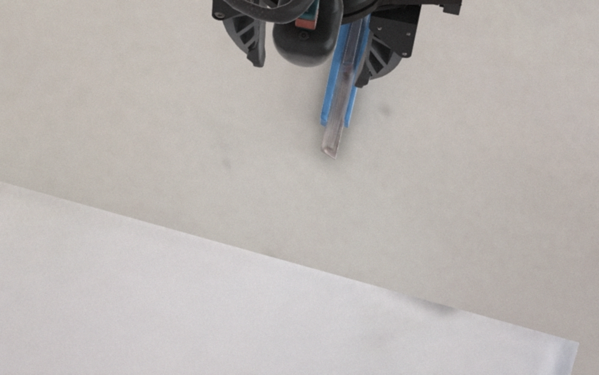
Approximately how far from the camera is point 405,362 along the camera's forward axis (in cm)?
118.1

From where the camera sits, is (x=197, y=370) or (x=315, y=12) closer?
(x=315, y=12)

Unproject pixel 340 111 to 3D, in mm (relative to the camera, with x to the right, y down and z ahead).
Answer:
(24, -45, 1351)

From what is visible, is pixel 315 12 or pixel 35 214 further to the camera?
pixel 35 214

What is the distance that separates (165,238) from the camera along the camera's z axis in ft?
3.932

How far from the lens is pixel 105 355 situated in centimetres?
117.9

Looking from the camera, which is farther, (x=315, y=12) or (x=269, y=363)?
(x=269, y=363)

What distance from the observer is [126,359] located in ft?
3.867

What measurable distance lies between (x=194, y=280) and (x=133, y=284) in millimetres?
32

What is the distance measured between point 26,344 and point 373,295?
18.2 cm

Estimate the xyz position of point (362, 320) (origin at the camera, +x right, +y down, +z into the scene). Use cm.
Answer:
(3.3, 6.9, 118.7)

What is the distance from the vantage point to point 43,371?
3.859 ft

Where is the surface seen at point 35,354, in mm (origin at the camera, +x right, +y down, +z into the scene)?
(-136, 86, 1179)

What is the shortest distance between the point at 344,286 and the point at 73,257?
0.469ft

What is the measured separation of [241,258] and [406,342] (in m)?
0.097

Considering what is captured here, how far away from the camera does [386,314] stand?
1.188 m

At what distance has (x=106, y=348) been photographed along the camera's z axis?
3.872ft

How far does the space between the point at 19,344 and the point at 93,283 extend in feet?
0.163

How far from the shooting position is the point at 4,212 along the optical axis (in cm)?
120.1

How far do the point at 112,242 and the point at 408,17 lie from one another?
0.637ft

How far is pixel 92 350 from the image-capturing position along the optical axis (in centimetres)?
118.0
